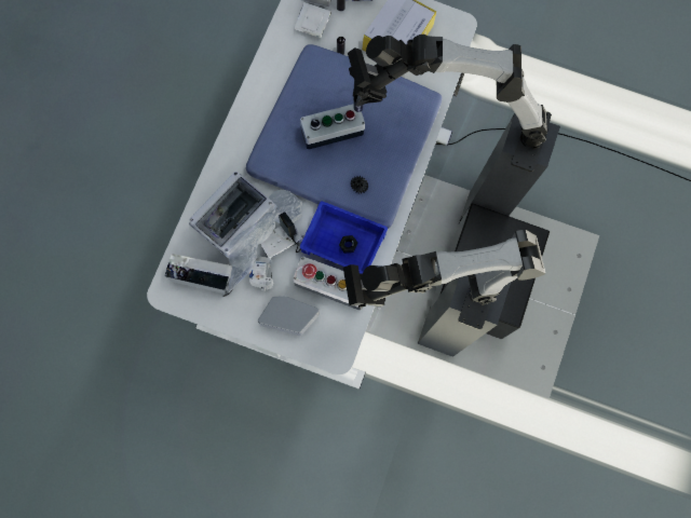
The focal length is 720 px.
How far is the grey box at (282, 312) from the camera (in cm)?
191.1
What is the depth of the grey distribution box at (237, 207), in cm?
195.7
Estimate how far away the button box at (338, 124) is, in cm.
202.3
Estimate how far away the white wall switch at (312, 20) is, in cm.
226.3
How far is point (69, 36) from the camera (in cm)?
297.6
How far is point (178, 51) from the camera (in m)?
2.973
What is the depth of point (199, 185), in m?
2.064
